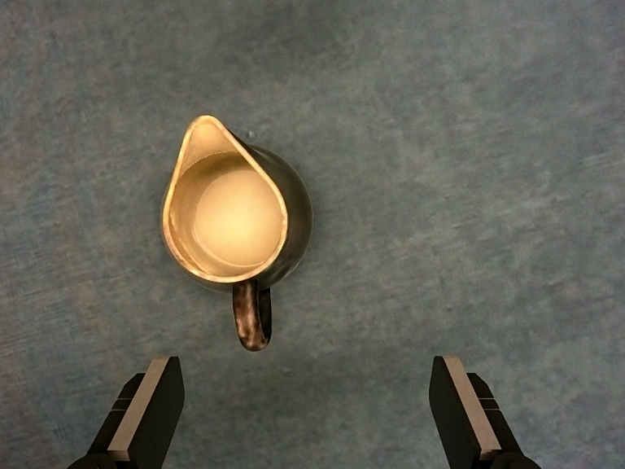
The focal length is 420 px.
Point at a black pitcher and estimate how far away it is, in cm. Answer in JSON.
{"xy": [249, 189], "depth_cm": 27.0}
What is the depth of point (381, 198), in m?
0.275
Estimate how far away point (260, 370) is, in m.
0.281
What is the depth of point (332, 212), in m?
0.275
